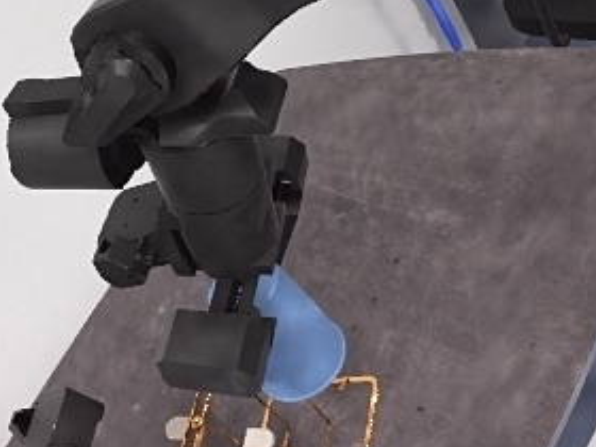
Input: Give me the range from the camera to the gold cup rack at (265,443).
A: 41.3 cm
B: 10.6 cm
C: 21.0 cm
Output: A
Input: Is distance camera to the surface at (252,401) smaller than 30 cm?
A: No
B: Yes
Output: A
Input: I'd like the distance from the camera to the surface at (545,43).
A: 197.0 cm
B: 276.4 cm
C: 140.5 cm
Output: A
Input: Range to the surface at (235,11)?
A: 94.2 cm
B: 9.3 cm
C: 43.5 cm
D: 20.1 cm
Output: D
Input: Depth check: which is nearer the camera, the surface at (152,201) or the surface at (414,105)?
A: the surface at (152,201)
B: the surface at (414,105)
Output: A
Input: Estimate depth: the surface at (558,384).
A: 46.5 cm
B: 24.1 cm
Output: A
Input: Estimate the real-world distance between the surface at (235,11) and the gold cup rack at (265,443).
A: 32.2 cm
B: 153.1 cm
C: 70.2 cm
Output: A
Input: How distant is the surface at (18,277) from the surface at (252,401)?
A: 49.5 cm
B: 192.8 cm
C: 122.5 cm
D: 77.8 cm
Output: A
